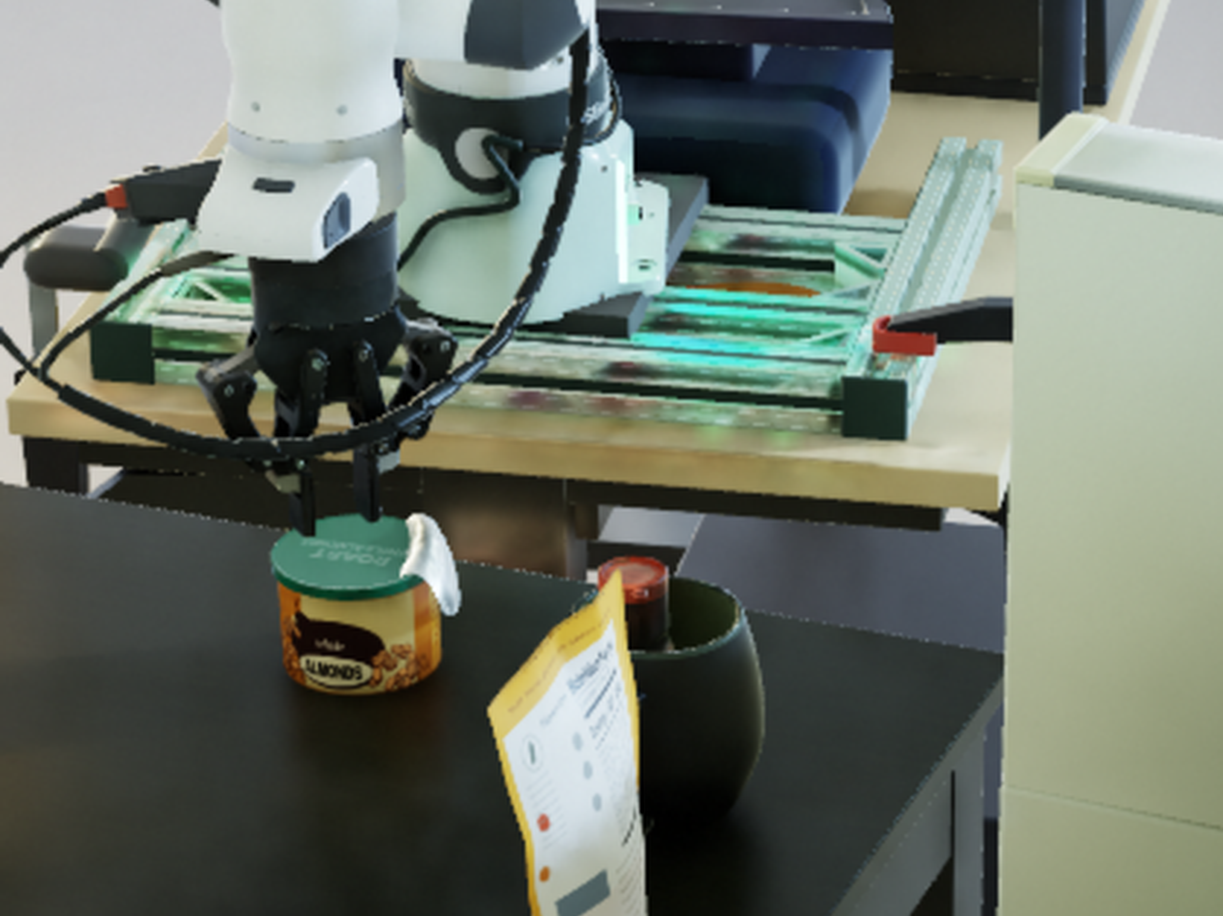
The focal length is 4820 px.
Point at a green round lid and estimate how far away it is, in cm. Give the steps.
Location: (366, 549)
Edge pixels: (272, 557), (407, 557)
Size in pixels = 407 - 272 = 135 px
Actual size ≈ 7.2 cm
Depth = focal length * actual size / size in pixels = 4820 * 7.2 / 135 = 257.1 cm
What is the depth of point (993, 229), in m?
3.166
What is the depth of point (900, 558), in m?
3.899
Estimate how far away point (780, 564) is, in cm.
388.8
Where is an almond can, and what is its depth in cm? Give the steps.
Location: (334, 649)
Edge pixels: (283, 663), (458, 578)
Size in pixels = sqrt((458 - 283)^2 + (663 - 578)^2) = 195 px
Actual size ≈ 10.6 cm
Depth = focal length * actual size / size in pixels = 4820 * 10.6 / 195 = 262.0 cm
